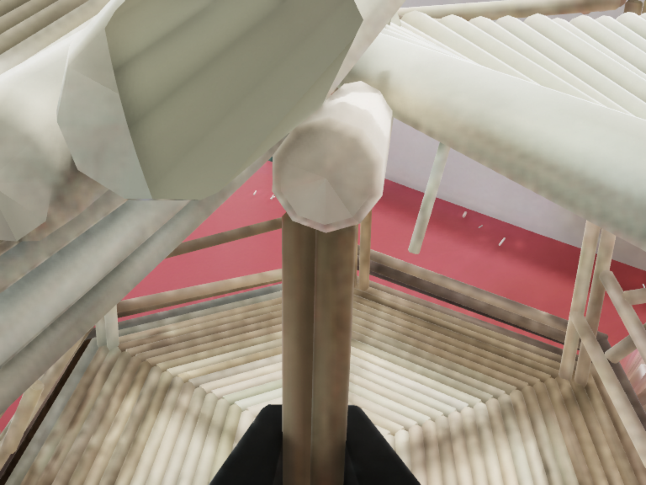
Which is nearer to the camera, would you say: the point at x=333, y=426 or the point at x=366, y=256?

the point at x=333, y=426

Of the point at x=208, y=249 and the point at x=466, y=413, which one is farther from the camera?

the point at x=208, y=249

So which is further, the point at x=311, y=111 or the point at x=629, y=56?

the point at x=629, y=56

